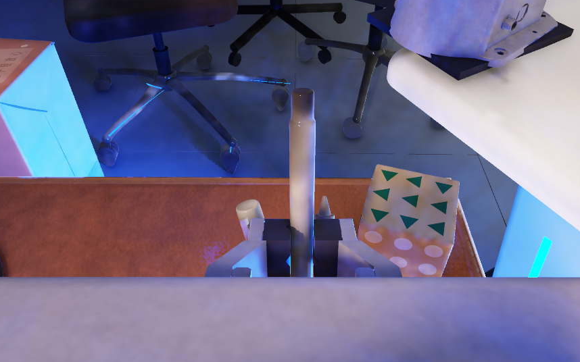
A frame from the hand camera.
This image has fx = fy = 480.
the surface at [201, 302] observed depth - 0.122 meters
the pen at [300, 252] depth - 0.177 meters
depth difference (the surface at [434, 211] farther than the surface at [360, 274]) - 0.159 meters
